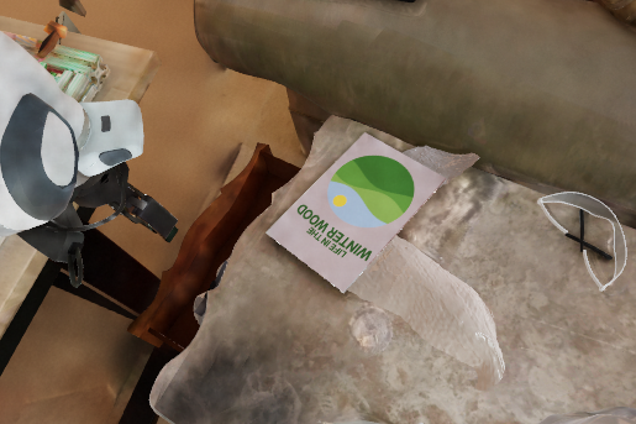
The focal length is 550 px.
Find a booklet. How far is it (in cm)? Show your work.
Position in the image: (356, 210)
Opposite edges: (304, 263), (402, 154)
Size in the image = sqrt((402 - 304)^2 + (263 - 154)^2) = 147 px
True size: about 22.7 cm
Depth = focal length * true size / size in the image = 550 * 22.7 / 147 = 84.9 cm
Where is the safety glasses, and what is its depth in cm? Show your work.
Position in the image: (594, 208)
Opposite edges: (564, 192), (621, 271)
Size in the image = sqrt((621 - 564)^2 + (271 - 192)^2) = 97 px
True size: about 12.2 cm
Depth = focal length * true size / size in the image = 550 * 12.2 / 97 = 69.2 cm
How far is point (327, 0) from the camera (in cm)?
83.0
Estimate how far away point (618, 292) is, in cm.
71.6
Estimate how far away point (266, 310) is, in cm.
78.9
